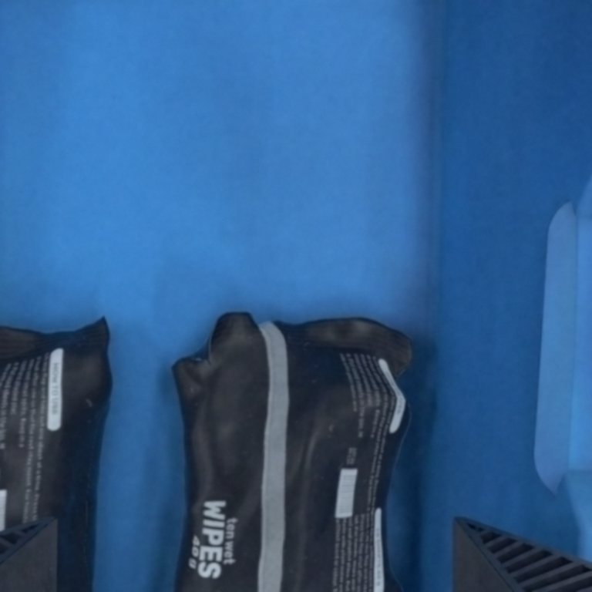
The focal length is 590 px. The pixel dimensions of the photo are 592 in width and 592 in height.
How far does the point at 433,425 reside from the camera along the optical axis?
0.213m

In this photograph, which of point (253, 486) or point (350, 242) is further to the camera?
point (350, 242)

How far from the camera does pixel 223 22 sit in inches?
8.41

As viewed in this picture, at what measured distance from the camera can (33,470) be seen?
17.1 cm

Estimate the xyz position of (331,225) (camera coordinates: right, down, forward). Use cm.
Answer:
(1.3, -2.6, 21.6)

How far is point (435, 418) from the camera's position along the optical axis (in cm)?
21.3

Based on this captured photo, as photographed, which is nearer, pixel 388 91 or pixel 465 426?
pixel 465 426

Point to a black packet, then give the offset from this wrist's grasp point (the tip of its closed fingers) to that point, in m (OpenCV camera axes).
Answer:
(280, 495), offset (0.005, -0.003, 0.029)

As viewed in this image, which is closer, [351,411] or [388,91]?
[351,411]

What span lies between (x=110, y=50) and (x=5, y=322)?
0.102 metres

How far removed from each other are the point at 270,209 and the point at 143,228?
46mm

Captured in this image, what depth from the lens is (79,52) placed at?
0.208 metres

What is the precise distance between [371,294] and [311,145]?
0.059 metres

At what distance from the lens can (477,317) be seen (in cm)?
19.2

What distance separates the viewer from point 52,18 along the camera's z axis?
0.680ft

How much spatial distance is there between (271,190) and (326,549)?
122 millimetres

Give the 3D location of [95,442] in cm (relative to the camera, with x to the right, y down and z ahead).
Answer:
(-6.5, 4.8, 19.2)

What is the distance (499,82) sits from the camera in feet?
0.603
